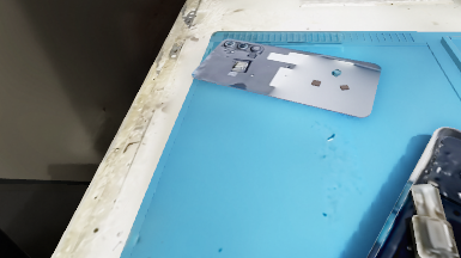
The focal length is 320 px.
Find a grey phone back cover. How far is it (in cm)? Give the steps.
Location: (228, 65)
Edge pixels: (209, 53), (375, 92)
Size in the image = sqrt((375 - 209)^2 + (92 - 53)^2) = 171 px
Physical size ≈ 15.0 cm
Depth = focal length * physical size / size in the image = 320 * 15.0 / 171 = 28.1 cm
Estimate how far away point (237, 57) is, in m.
0.301
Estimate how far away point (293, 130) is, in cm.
22.8
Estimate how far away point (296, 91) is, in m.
0.256
